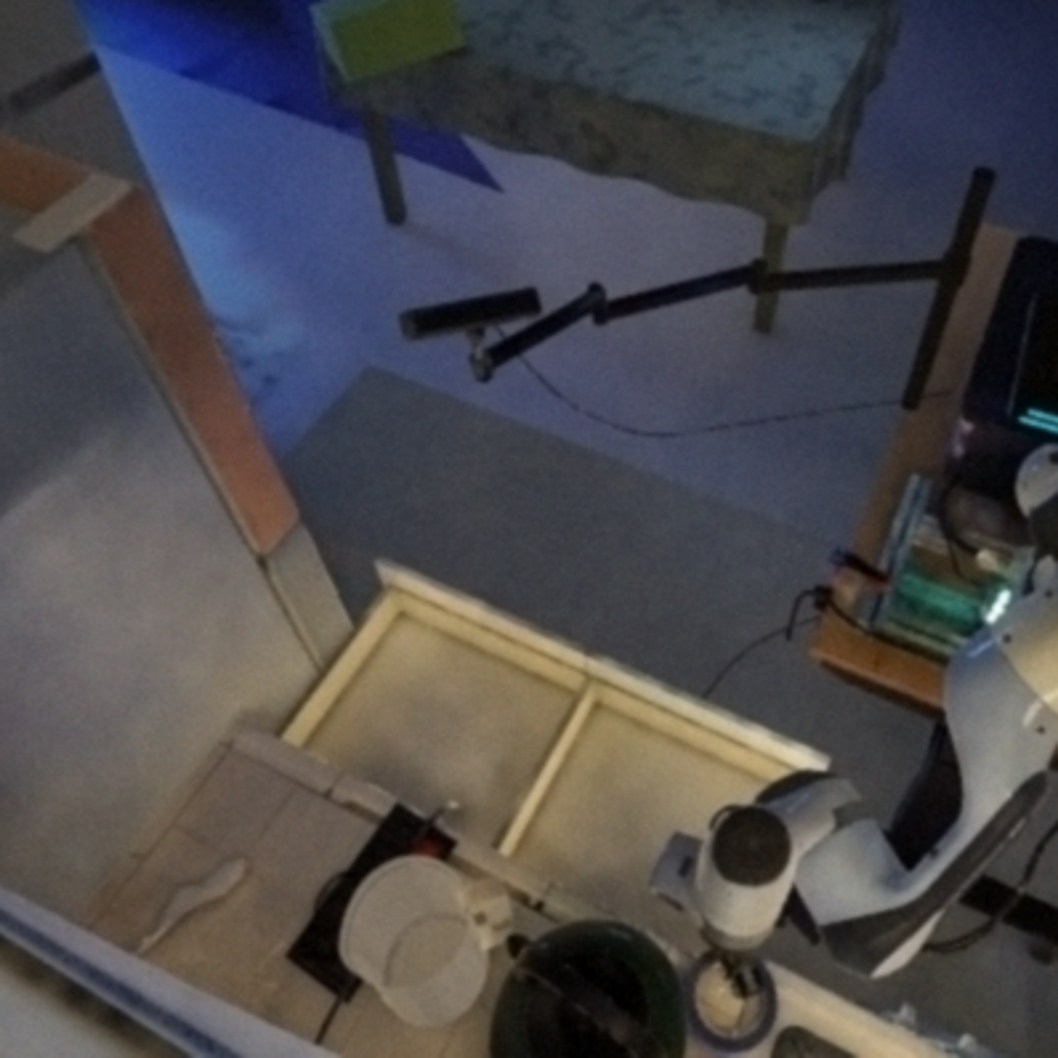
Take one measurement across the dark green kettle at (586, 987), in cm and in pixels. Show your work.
Physical span ≈ 19.9 cm
Edges: (499, 987), (683, 987)
Span in pixels = 683 - 499 = 184 px
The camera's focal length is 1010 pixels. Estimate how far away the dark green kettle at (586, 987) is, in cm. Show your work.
Distance from the camera = focal length · physical span / span in pixels = 1010 · 19.9 / 184 = 109.2 cm
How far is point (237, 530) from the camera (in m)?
1.250
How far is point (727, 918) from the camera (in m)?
0.937
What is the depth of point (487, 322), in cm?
125.7
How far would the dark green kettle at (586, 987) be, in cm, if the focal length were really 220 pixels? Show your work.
Distance from the camera = focal length · physical span / span in pixels = 220 · 19.9 / 184 = 23.8 cm
